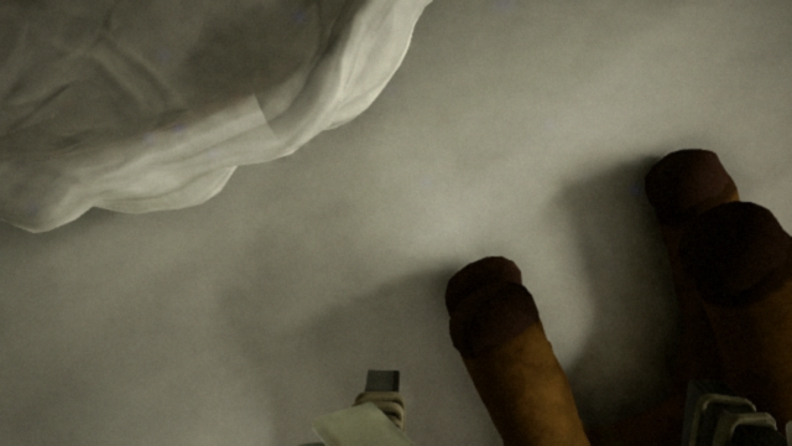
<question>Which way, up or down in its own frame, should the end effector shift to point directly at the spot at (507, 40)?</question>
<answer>up</answer>
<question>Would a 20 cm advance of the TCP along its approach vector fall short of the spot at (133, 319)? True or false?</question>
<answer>false</answer>
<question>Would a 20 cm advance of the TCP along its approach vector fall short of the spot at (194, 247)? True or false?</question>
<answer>false</answer>
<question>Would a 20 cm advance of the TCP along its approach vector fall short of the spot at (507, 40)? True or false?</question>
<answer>false</answer>
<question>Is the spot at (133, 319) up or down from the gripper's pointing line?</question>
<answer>down</answer>
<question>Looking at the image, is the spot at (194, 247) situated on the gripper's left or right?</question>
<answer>left</answer>
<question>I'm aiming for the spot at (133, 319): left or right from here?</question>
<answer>left</answer>
